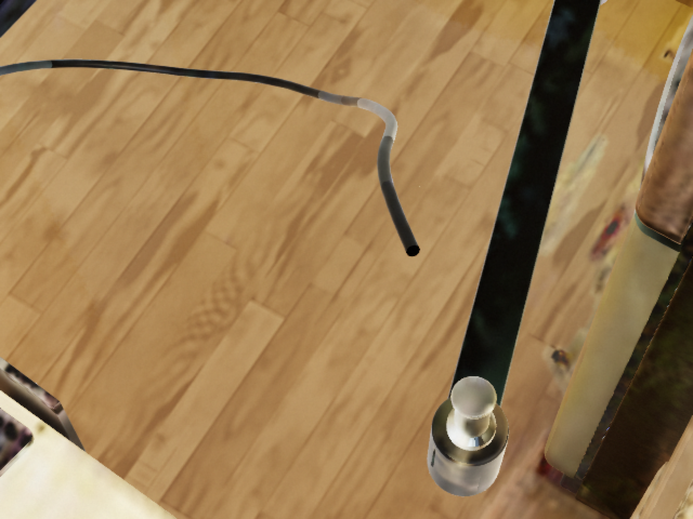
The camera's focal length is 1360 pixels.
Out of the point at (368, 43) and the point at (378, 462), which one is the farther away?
the point at (368, 43)

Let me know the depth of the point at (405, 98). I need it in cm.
around 197 cm

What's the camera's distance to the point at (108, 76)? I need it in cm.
around 199 cm

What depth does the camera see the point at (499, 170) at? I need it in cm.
around 191 cm

